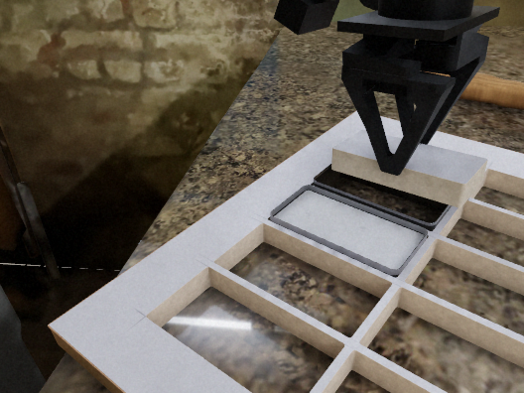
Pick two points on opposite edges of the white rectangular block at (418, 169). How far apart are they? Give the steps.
Real size ≈ 10.7 cm
Endpoints: (332, 150), (480, 184)
Apparent size = √((480 − 332)² + (184 − 150)²) = 152 px
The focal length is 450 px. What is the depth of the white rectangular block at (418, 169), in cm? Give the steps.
Distance from the camera = focal length × real size ÷ apparent size = 450 × 10.7 ÷ 152 = 31.7 cm
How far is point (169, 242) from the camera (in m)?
0.32
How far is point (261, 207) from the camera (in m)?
0.35
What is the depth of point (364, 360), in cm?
24.2
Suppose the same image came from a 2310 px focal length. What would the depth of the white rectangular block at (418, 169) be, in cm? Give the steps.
Distance from the camera = focal length × real size ÷ apparent size = 2310 × 10.7 ÷ 152 = 162.6 cm
